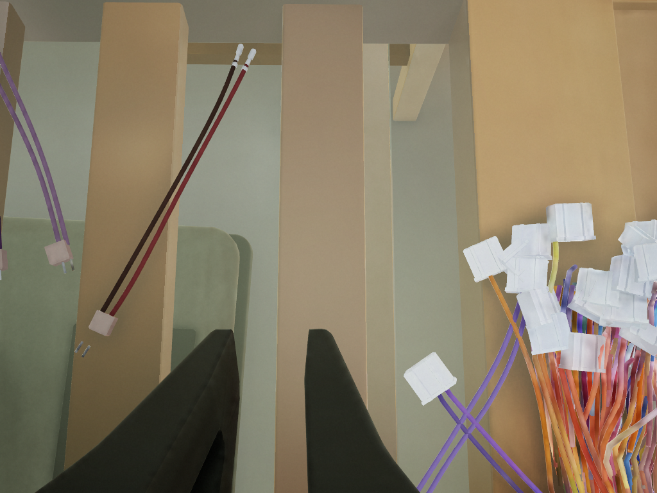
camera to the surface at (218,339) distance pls 8.3 cm.
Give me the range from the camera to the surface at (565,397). 14.1 cm.
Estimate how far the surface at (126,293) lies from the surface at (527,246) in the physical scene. 10.6 cm.
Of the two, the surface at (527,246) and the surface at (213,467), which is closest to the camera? The surface at (213,467).
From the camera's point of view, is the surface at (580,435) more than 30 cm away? No.
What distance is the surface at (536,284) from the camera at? 14.5 cm.
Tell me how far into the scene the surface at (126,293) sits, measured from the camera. 15.3 cm.
